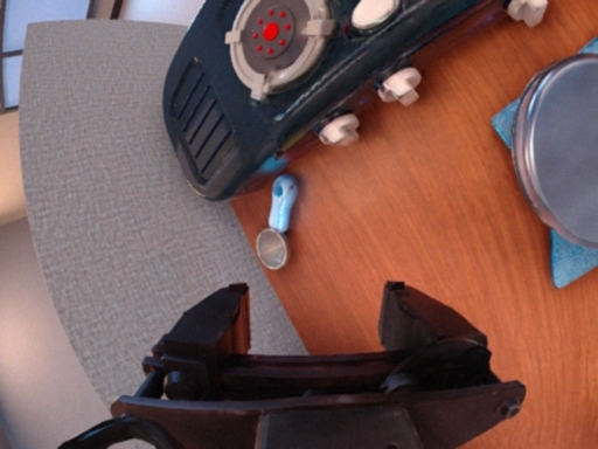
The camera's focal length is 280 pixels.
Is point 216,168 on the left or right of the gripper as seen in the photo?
I'm going with left.
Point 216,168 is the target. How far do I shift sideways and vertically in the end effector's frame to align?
It's 7.6 cm to the left and 6.6 cm up.
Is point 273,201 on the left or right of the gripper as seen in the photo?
I'm going with left.
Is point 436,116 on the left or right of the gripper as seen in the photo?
I'm going with right.
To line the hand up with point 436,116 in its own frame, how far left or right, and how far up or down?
The in-plane displacement from the gripper axis to point 436,116 amounts to 7.6 cm to the right and 9.4 cm up.
